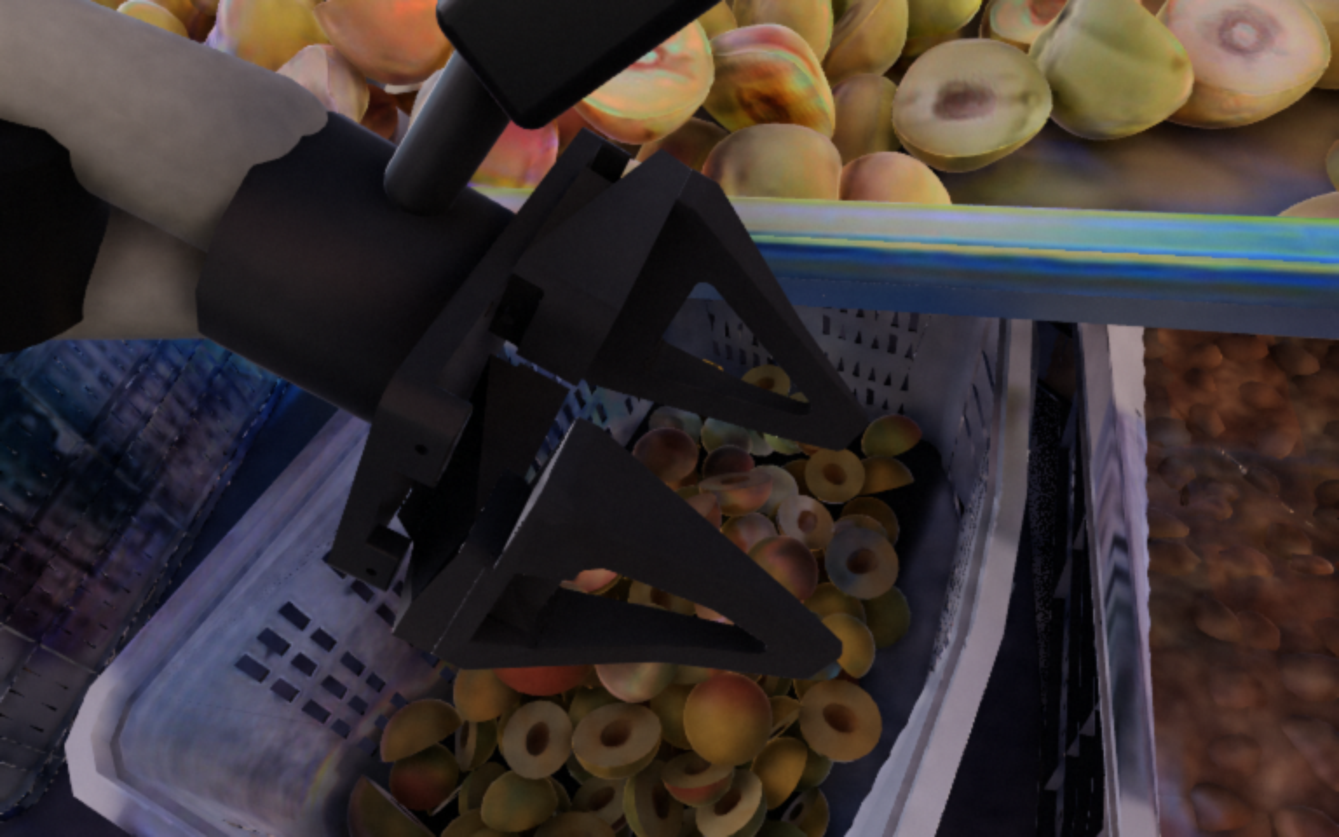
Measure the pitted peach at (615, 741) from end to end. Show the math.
Real size ≈ 5.5 cm
Edge pixels: (571, 741), (660, 741)
Apparent size = 660 - 571 = 89 px
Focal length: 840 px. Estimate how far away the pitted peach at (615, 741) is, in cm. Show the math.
Distance from the camera = focal length * real size / apparent size = 840 * 5.5 / 89 = 51.9 cm
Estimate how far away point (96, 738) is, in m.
0.385
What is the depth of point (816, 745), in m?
0.527
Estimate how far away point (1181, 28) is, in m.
0.336
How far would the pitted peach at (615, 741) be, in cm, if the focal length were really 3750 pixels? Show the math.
Distance from the camera = focal length * real size / apparent size = 3750 * 5.5 / 89 = 231.7 cm
